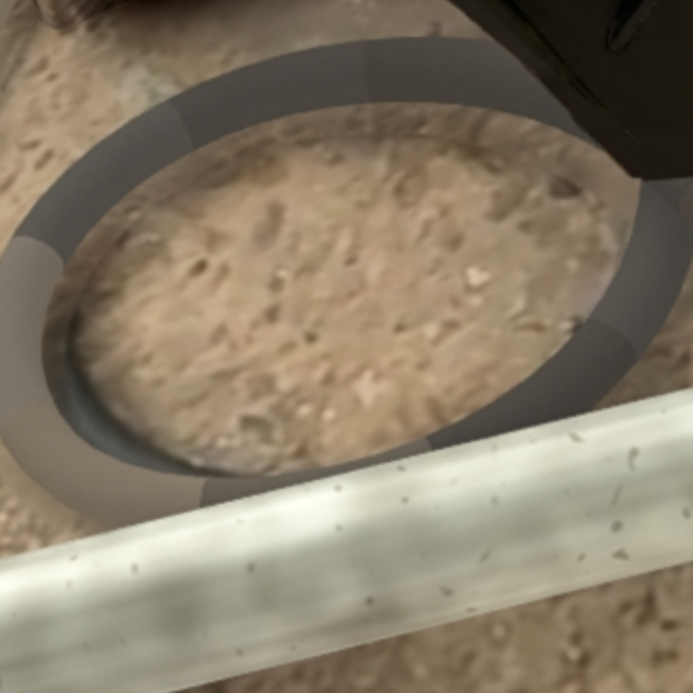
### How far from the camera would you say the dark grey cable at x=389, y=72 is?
Approx. 47.1 centimetres

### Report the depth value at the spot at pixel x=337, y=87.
Approx. 47.5 centimetres

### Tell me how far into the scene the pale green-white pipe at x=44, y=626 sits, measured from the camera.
Approx. 38.0 centimetres

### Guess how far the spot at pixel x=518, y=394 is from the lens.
Approx. 41.6 centimetres

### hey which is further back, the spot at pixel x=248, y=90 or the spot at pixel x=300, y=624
The spot at pixel x=248, y=90

